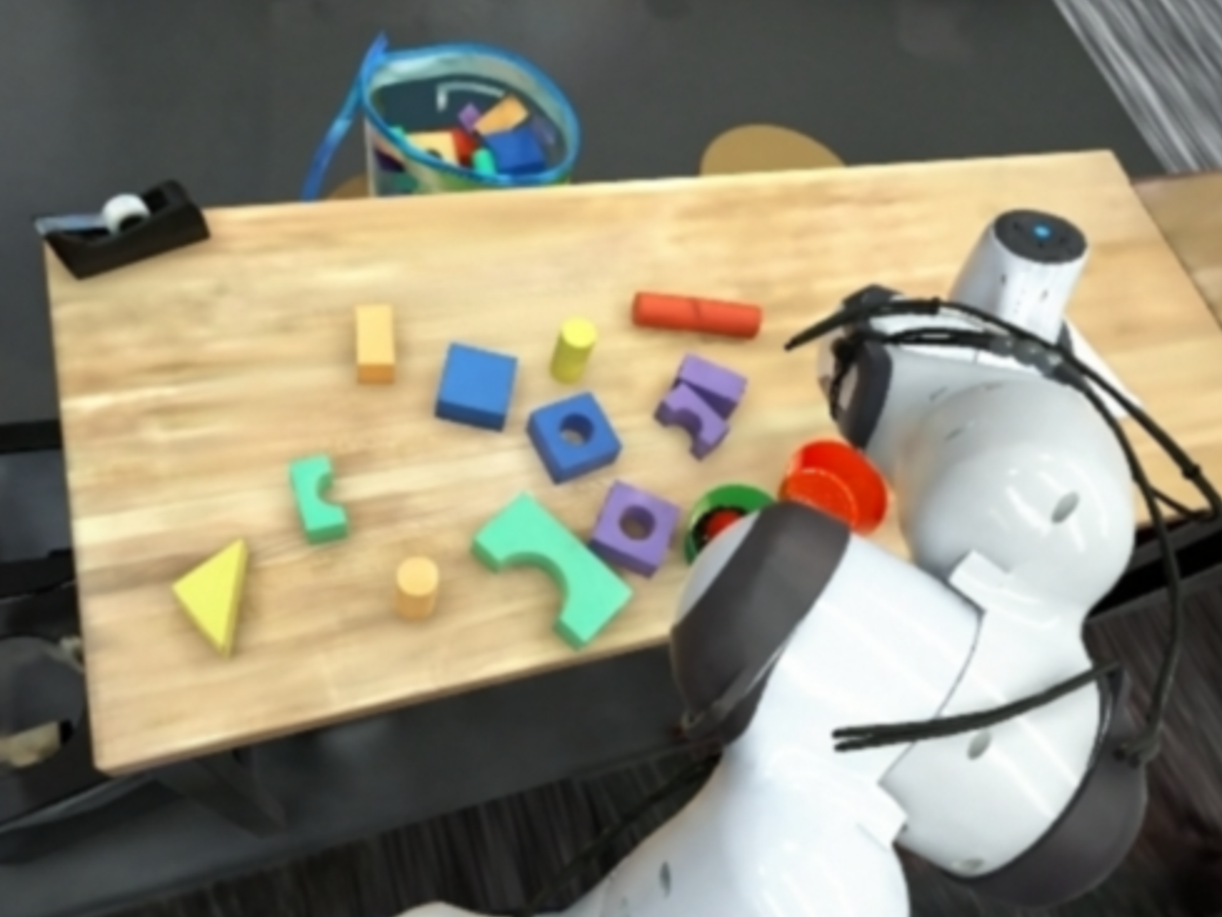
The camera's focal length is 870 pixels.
The estimated width of the blue block at x=563, y=418 is 0.084 m.
The estimated width of the blue solid block at x=463, y=393 is 0.072 m.
Seen from the camera, the blue block at x=563, y=418 lies at a depth of 0.928 m.
Measured from the camera, the closer of the beige wooden cylinder block at x=426, y=575 and the blue solid block at x=463, y=393 is the beige wooden cylinder block.
